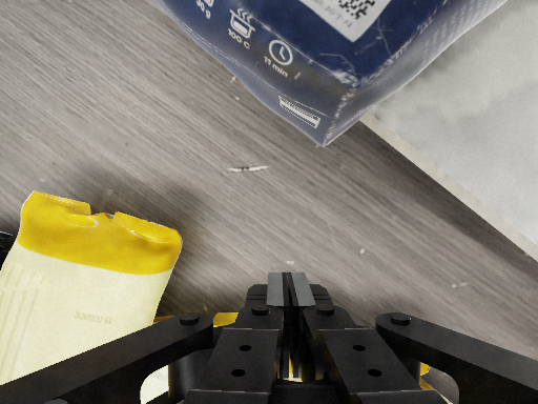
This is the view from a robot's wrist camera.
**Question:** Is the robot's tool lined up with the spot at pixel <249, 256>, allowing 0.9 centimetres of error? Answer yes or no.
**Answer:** No.

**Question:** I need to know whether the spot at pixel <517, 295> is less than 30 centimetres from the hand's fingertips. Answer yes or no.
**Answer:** Yes.

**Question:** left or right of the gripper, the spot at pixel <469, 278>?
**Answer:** right

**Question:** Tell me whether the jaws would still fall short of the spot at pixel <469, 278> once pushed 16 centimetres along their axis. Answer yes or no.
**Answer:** No.

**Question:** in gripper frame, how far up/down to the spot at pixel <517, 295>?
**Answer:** 2.7 centimetres down.

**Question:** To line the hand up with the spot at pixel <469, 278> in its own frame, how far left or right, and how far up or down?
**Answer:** 10.9 centimetres to the right; 1.8 centimetres down.

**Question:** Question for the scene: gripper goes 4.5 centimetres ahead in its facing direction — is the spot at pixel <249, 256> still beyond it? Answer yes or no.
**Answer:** Yes.

